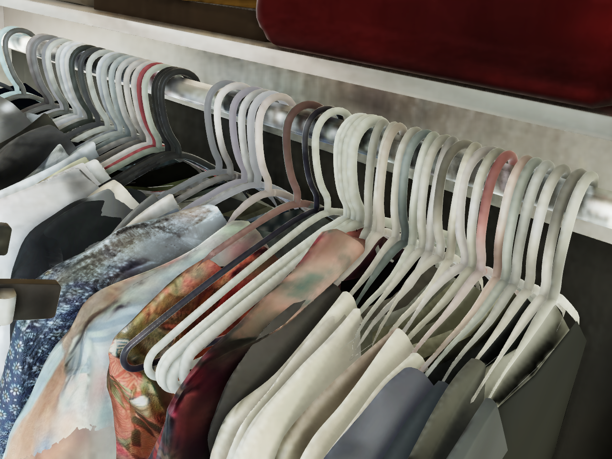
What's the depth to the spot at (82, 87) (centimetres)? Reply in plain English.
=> Along the camera's viewing axis, the spot at (82, 87) is 80.5 cm out.
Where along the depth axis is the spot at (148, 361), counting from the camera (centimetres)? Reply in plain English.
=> The spot at (148, 361) is at a depth of 51.8 cm.
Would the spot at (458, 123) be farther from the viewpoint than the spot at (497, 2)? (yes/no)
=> Yes.
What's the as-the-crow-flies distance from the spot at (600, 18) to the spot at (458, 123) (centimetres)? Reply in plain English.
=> The segment joining the spot at (600, 18) and the spot at (458, 123) has a length of 33.5 cm.
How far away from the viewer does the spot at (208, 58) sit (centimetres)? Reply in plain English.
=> The z-distance from the camera to the spot at (208, 58) is 100.1 cm.
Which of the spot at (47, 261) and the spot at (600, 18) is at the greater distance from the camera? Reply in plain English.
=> Checking the spot at (47, 261) against the spot at (600, 18), the farther from the camera turns out to be the spot at (47, 261).
